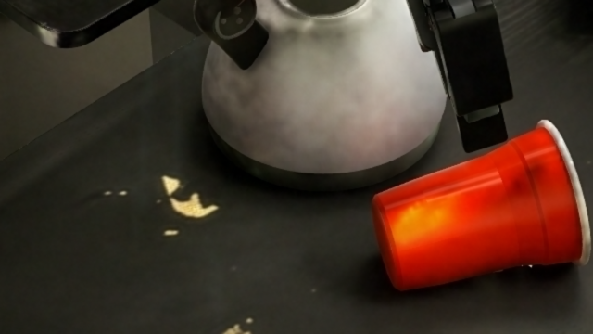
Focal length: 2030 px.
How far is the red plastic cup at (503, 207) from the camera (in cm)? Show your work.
True span ≈ 10.9 cm
Edge pixels: (377, 239), (580, 188)
Apparent span = √((580 − 377)² + (239 − 188)²) = 209 px
Depth = focal length × true span / apparent span = 2030 × 10.9 / 209 = 105.9 cm
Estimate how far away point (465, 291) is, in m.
1.060
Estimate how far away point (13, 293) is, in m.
1.063
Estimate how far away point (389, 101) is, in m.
1.090
